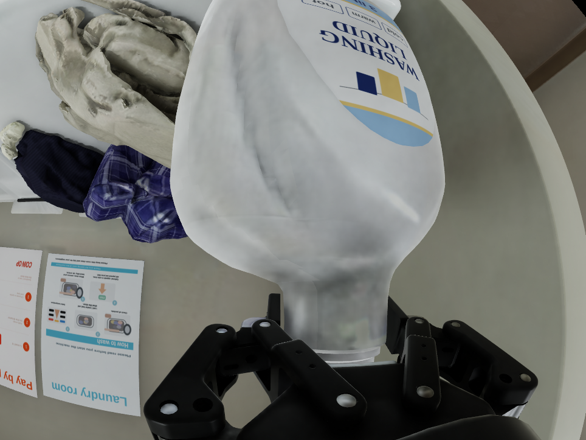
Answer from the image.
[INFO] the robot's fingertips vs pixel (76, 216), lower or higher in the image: Lower
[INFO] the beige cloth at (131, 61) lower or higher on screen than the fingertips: Higher
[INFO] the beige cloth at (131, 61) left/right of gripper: Left
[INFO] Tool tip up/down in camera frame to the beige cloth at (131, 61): Up
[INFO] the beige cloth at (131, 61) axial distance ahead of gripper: 0.085 metres
